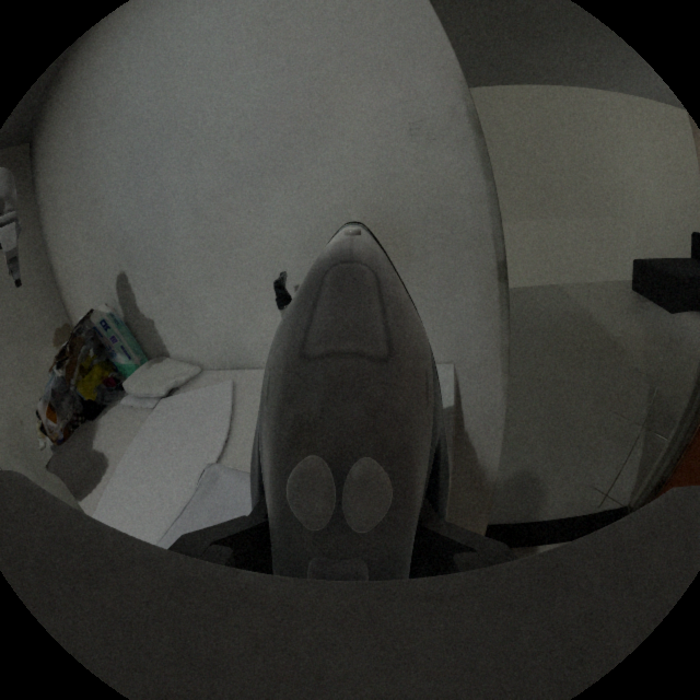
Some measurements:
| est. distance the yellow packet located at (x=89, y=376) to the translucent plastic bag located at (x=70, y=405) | 0.13 m |
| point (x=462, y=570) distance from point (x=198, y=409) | 0.68 m |
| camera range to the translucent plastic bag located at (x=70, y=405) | 0.66 m |
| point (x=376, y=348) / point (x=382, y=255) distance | 0.05 m |
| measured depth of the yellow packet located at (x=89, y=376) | 0.74 m |
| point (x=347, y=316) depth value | 0.07 m |
